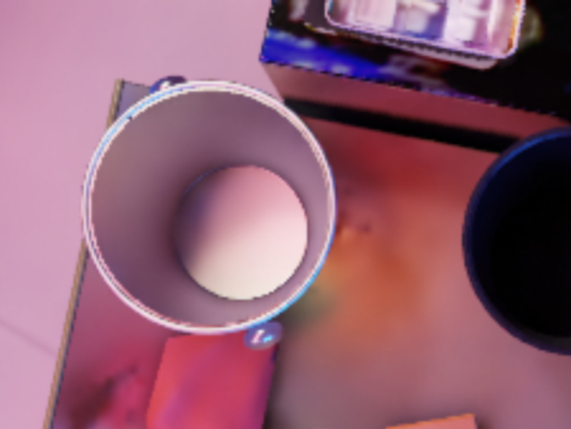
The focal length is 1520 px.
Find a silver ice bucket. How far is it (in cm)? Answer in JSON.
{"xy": [178, 189], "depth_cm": 131.2}
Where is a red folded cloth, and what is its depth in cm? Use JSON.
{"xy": [199, 397], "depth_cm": 130.5}
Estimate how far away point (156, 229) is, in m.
1.291
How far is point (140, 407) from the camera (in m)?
1.319
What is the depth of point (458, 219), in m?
1.330
